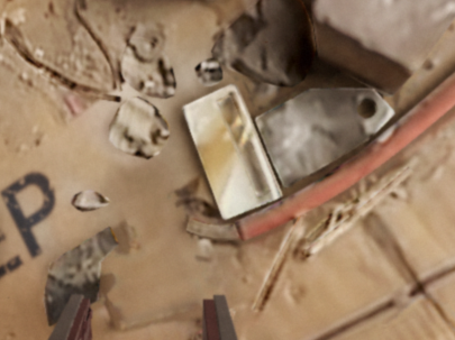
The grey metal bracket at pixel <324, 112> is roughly 25 mm across.
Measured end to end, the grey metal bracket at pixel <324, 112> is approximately 40 mm.
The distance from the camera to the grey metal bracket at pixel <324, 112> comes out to 173 mm.
